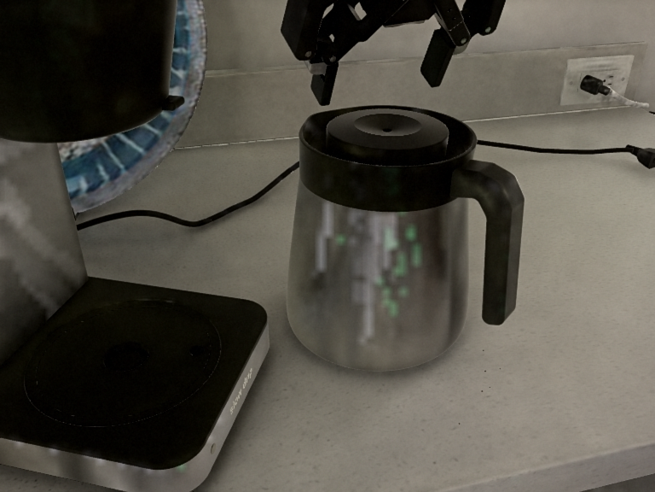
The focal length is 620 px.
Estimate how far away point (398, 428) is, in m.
0.443
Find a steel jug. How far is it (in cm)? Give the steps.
Location: (410, 305)
Opposite edges: (292, 231), (521, 248)
Apparent size = sqrt((521 - 292)^2 + (248 - 231)^2) = 230 px
True size: about 17.0 cm
Depth = focal length * true size / apparent size = 620 * 17.0 / 230 = 45.8 cm
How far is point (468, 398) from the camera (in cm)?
46.9
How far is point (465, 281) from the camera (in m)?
0.494
